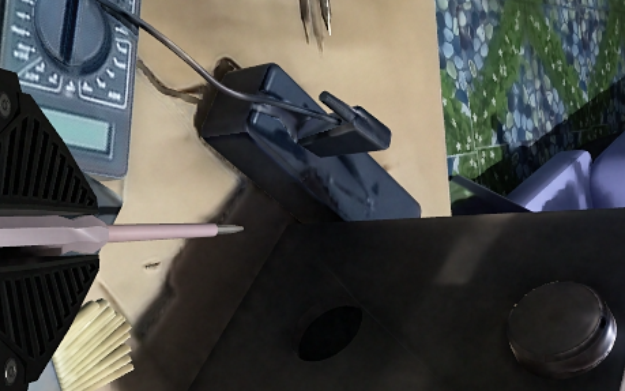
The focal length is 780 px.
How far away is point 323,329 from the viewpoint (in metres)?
0.412

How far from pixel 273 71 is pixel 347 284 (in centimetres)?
12.2

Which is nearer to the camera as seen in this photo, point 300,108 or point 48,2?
point 48,2

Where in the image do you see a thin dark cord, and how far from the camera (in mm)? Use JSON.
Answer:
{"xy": [232, 93], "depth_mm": 384}

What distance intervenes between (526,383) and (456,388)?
0.030 m

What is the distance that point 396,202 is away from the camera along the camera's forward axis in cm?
51.4

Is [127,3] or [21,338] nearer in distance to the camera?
[21,338]

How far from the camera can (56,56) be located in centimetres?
33.9

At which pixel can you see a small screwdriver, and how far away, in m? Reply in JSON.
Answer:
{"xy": [49, 237], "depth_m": 0.209}

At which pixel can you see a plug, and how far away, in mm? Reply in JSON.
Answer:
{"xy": [334, 141], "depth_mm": 424}

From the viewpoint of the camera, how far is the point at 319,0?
19.53 inches

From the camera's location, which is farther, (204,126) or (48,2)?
(204,126)

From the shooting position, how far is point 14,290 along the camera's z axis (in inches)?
6.38

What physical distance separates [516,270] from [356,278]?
90mm

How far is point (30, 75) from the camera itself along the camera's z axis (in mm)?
331

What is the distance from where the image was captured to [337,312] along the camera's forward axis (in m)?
0.416

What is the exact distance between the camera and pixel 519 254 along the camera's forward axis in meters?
0.364

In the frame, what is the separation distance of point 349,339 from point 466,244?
76mm

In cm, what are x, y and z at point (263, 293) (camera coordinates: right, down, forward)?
(-2.8, 5.6, 44.4)

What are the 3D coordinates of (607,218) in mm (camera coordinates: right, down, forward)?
(134, 11, 352)
